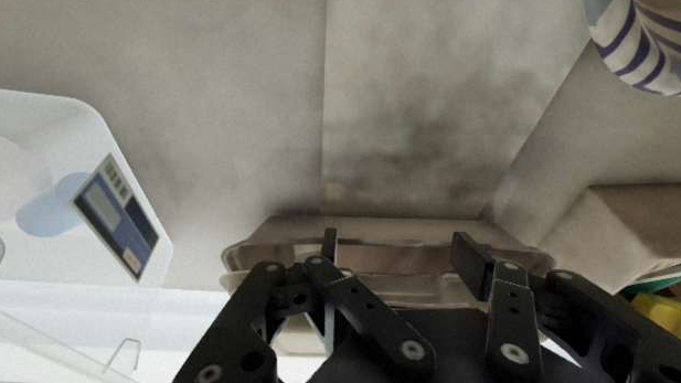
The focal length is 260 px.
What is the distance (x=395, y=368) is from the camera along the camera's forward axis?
6.3cm

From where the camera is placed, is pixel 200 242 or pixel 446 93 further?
pixel 200 242

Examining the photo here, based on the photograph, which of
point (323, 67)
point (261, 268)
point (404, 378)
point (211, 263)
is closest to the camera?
point (404, 378)

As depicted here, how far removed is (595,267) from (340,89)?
21.6 cm

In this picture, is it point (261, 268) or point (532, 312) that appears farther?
point (261, 268)

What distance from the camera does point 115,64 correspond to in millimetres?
142

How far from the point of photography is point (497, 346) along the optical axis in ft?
0.222

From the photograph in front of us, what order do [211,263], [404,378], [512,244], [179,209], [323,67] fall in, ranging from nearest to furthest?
[404,378]
[323,67]
[512,244]
[179,209]
[211,263]

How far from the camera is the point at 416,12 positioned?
4.70 inches

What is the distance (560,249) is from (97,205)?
33.4 centimetres

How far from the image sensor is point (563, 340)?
10.3 centimetres

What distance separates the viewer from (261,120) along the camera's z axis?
0.162 meters

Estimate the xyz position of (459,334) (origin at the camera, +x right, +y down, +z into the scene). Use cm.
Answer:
(3.6, 4.4, 7.9)

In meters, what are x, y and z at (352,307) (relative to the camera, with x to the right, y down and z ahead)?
(0.004, 0.036, 0.080)

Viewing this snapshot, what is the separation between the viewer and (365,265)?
0.270 m

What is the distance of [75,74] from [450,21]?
0.656ft

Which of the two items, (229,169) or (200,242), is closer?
(229,169)

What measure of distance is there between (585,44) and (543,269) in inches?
5.80

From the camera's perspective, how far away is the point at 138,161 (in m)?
0.187

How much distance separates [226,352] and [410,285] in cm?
12.0

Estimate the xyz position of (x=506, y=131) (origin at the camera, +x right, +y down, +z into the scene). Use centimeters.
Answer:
(10.1, -3.7, 16.0)

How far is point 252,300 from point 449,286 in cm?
12.2

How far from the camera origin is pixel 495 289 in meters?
0.091
